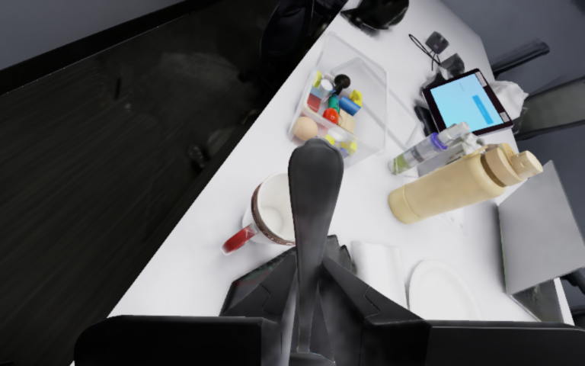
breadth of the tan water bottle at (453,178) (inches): 3.5
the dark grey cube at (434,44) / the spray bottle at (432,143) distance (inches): 44.8
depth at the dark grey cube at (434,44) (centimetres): 124.0
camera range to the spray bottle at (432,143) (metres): 0.496
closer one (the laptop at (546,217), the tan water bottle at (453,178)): tan water bottle
